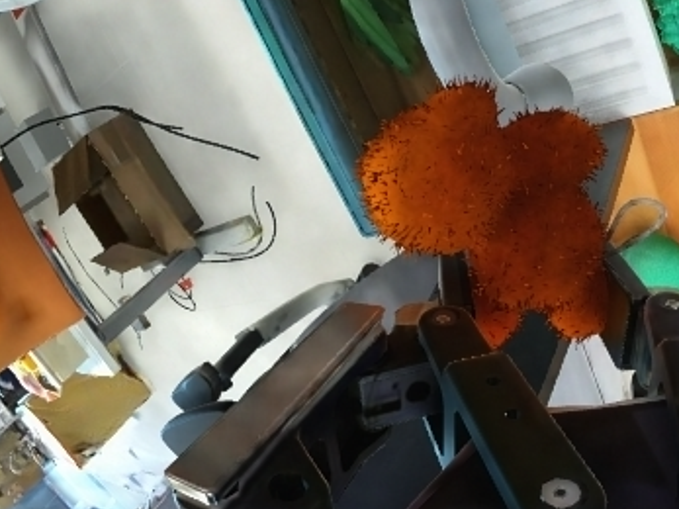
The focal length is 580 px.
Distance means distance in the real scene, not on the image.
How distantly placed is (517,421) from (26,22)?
1983 mm

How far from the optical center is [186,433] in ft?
2.19

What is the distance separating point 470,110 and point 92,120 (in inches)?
71.70

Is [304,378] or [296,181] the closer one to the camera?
[304,378]

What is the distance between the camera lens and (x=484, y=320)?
0.499ft

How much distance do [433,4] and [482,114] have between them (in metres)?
0.08

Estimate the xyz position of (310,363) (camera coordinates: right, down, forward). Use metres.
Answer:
(-0.005, 0.019, 0.103)

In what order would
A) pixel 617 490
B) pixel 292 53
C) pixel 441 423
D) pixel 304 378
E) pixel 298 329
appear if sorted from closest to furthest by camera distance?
pixel 617 490 < pixel 304 378 < pixel 441 423 < pixel 292 53 < pixel 298 329

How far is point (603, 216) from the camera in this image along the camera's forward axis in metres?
0.28

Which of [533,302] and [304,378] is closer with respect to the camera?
[304,378]

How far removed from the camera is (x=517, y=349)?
22.9 cm

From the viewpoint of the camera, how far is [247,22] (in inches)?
47.01

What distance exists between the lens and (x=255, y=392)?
9.6 centimetres

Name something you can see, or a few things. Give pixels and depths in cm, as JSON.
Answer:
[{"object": "carton", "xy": [149, 196], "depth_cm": 156.2}, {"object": "orange fuzzy toy", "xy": [443, 175], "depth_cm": 12.2}]

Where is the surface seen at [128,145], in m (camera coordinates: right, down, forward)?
(-0.600, -0.292, 1.538)

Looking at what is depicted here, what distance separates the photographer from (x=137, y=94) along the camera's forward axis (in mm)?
1518

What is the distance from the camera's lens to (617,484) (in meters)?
0.07

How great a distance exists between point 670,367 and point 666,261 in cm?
33.4
